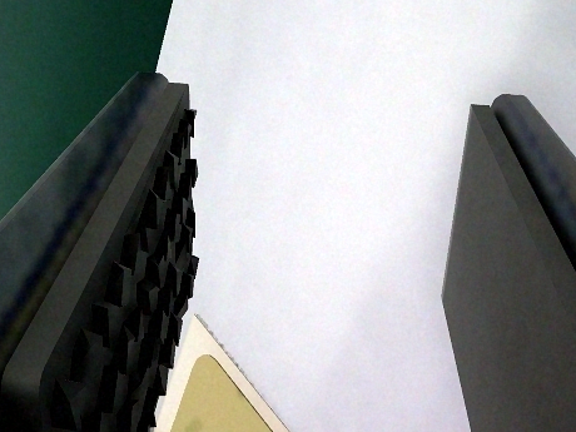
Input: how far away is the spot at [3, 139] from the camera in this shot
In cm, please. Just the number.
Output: 38.8
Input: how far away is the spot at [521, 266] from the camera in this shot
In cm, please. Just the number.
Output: 6.1
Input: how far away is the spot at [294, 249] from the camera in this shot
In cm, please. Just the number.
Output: 15.3
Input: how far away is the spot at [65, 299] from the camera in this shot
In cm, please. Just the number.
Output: 4.8
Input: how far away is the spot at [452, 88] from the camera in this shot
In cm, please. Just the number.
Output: 12.5
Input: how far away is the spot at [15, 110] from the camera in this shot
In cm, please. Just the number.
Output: 37.6
